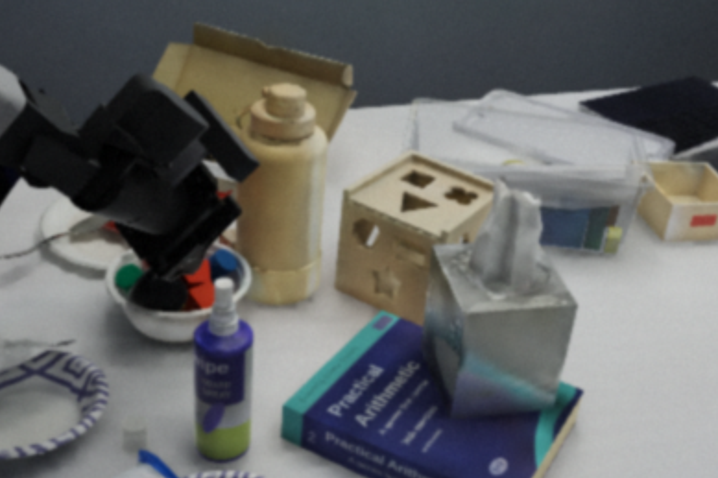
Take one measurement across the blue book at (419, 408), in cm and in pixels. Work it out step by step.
True size ≈ 24.4 cm
Endpoints: (324, 364), (548, 468)
Apparent size = √((548 − 324)² + (468 − 364)²) = 247 px
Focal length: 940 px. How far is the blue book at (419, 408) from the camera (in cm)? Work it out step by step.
Depth = focal length × true size / apparent size = 940 × 24.4 / 247 = 92.9 cm
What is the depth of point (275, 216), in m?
1.03
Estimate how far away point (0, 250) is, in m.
1.12
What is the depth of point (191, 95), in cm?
85.8
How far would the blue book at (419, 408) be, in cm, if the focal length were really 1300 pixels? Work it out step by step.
Depth = focal length × true size / apparent size = 1300 × 24.4 / 247 = 128.4 cm
